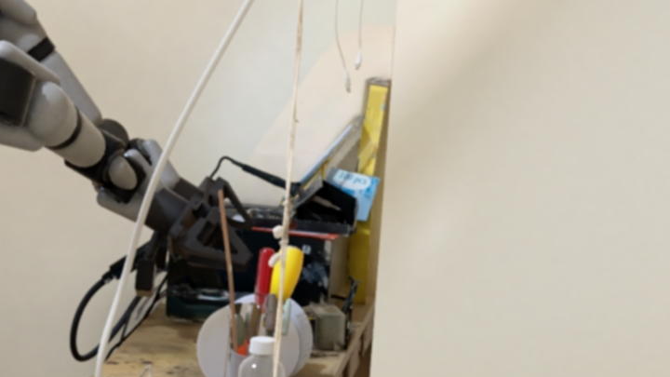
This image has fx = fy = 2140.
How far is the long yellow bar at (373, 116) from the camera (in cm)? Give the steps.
Physical size ≈ 15.6 cm
Edges: (364, 174), (380, 78)
Size in the image = √((380 - 364)² + (174 - 78)²) = 97 px
Depth = focal length × physical size / size in the image = 2140 × 15.6 / 97 = 344.2 cm
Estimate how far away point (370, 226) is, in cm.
344.4
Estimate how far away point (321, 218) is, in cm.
337.5
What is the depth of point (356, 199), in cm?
334.8
